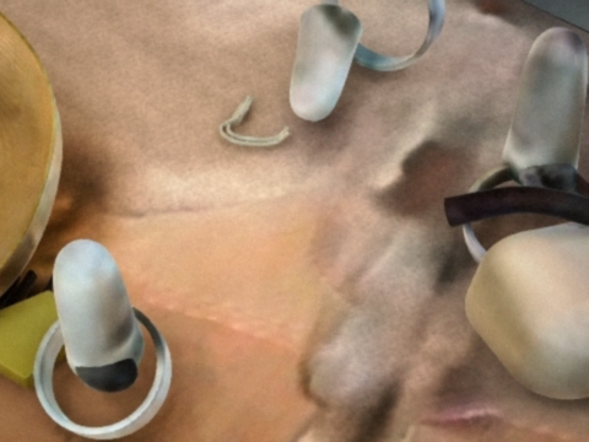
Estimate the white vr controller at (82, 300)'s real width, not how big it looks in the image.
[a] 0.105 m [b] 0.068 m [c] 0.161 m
b
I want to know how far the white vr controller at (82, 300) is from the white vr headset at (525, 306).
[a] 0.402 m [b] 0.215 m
b
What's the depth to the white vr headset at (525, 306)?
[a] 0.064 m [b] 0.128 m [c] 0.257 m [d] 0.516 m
d
